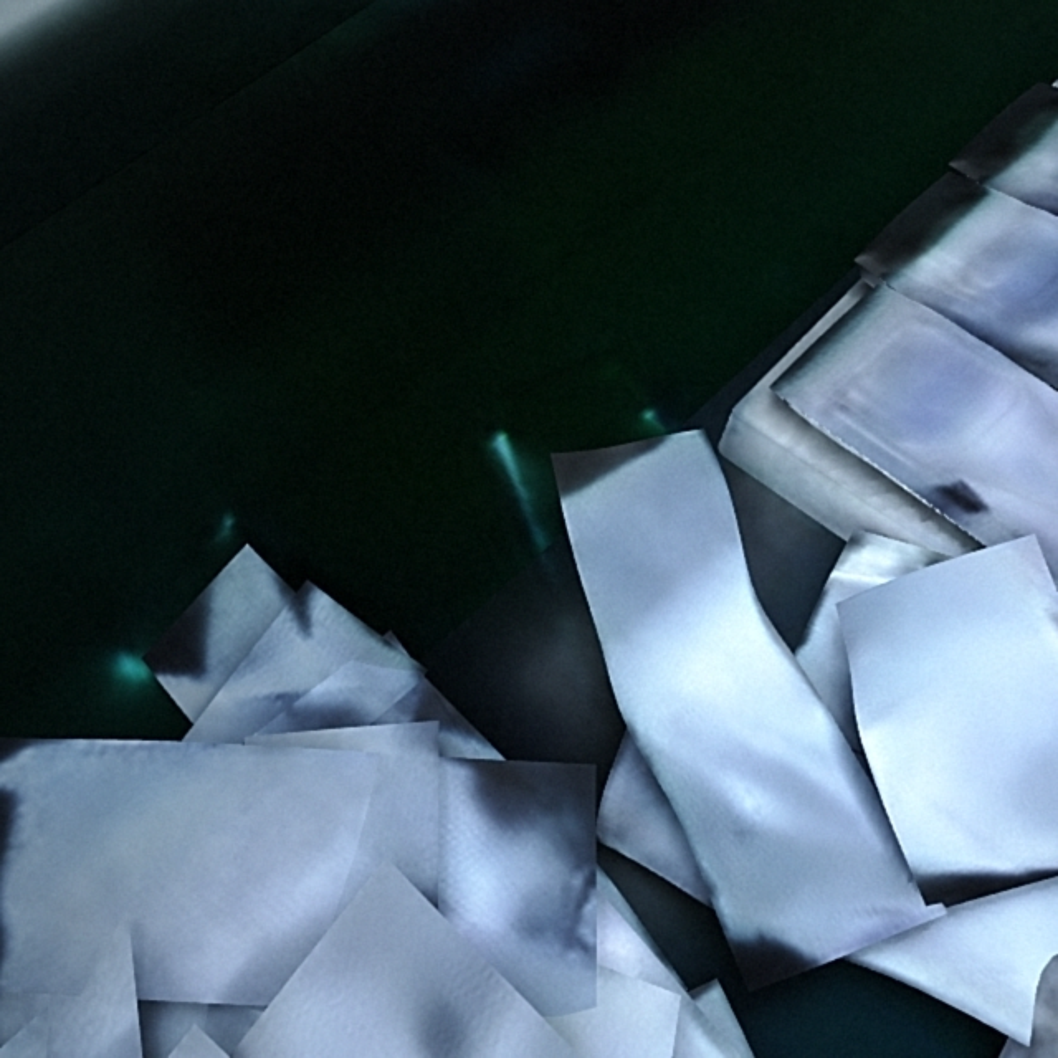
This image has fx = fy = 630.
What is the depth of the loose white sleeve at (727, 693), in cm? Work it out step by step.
True size ≈ 6.0 cm
Edge pixels: (632, 737), (797, 661)
Size in the image = √((797 - 632)² + (737 - 661)²) = 182 px
Distance = focal length × true size / size in the image = 630 × 6.0 / 182 = 20.8 cm
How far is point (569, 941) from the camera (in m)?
0.154
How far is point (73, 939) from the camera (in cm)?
15.2
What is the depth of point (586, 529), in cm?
22.3
